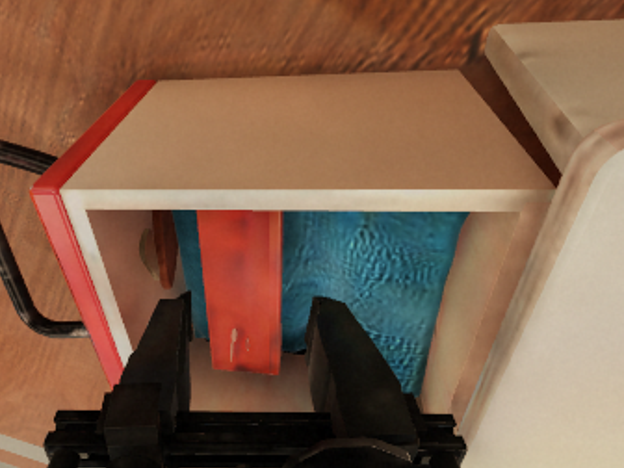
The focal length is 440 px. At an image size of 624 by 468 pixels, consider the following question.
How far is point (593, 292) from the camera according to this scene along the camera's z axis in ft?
0.318

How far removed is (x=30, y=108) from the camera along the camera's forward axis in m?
0.178

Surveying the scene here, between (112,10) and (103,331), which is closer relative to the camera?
(103,331)

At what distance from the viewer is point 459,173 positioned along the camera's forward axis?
4.26 inches

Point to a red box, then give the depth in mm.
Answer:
(255, 247), 147 mm

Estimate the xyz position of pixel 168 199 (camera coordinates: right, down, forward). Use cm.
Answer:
(-3.6, -0.8, 10.4)

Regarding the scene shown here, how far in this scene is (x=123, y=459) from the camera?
9.2 centimetres

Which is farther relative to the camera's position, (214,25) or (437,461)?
(214,25)

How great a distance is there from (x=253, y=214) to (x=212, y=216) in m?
0.013

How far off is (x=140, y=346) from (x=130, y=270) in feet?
0.112

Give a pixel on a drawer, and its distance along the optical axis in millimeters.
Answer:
[285,155], 117 millimeters

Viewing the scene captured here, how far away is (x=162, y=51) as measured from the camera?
0.167 m

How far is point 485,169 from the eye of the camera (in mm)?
110

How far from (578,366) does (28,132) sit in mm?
214

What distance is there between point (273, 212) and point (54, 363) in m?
0.234

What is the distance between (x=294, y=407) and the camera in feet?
0.575

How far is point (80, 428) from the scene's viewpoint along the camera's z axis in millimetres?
98

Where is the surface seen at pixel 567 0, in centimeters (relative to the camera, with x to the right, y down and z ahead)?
(8.0, -7.5, 16.3)

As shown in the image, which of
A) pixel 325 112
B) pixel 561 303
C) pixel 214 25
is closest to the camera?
pixel 561 303
